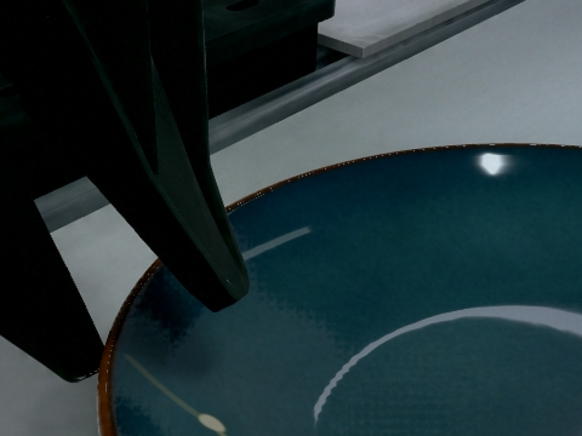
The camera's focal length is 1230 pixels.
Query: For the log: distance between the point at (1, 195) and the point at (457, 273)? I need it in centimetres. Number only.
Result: 12.2
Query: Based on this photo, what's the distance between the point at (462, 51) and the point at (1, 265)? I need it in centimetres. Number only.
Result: 29.0
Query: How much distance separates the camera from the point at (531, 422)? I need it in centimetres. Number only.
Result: 27.5
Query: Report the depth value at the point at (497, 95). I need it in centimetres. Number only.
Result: 46.0
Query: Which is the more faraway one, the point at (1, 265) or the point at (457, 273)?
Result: point at (457, 273)
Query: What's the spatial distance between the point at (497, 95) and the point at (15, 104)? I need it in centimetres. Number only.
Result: 18.6
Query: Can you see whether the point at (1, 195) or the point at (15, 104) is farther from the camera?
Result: point at (15, 104)
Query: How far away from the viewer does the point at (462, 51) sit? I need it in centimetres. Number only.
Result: 49.8
